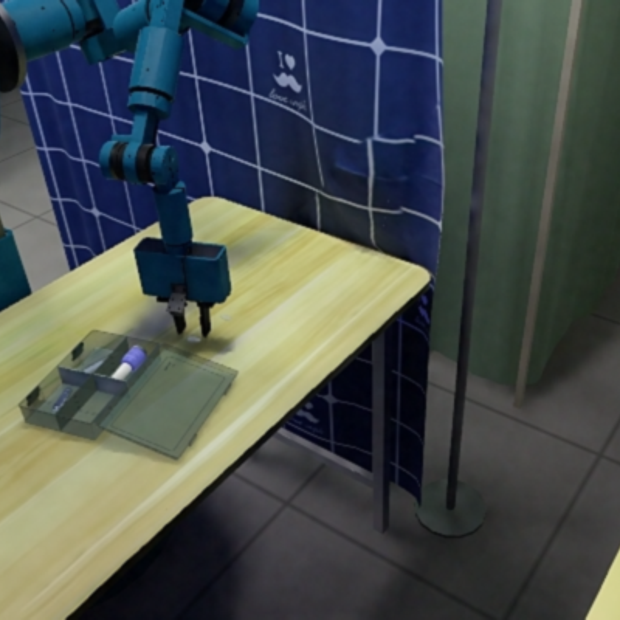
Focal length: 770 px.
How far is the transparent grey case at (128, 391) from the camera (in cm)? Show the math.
Physical size ≈ 27.2 cm
Endpoints: (49, 372), (211, 411)
Size in the image = sqrt((211 - 49)^2 + (411 - 372)^2) = 167 px
Distance from the camera = focal length * physical size / size in the image = 770 * 27.2 / 167 = 125.4 cm
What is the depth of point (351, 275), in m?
1.480
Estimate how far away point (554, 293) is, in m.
2.109
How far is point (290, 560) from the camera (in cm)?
183.6
